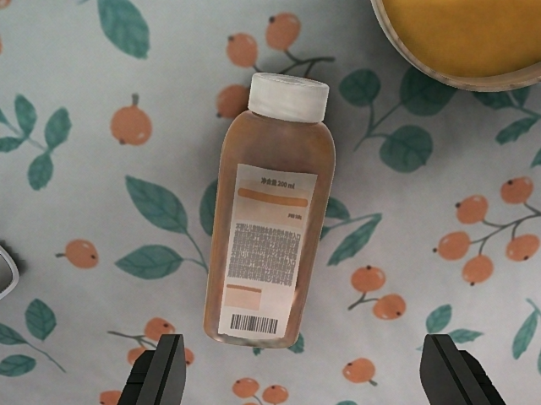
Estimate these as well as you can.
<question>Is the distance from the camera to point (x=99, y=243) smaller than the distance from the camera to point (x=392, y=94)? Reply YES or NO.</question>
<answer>NO</answer>
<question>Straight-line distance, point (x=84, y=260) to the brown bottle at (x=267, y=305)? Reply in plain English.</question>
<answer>It comes to 13.1cm.</answer>
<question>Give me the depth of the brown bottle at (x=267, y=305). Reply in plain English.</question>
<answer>I'd say 25.1cm.</answer>
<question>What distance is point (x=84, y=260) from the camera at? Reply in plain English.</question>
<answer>Point (x=84, y=260) sits about 28.4cm away.</answer>
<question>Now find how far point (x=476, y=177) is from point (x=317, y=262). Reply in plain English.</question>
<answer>11.5cm or so.</answer>
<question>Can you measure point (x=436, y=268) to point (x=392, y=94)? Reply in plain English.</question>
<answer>About 12.5cm apart.</answer>
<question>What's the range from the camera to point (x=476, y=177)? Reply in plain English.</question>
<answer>26.2cm or so.</answer>
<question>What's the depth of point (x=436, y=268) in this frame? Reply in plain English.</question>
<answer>Maybe 28.7cm.</answer>
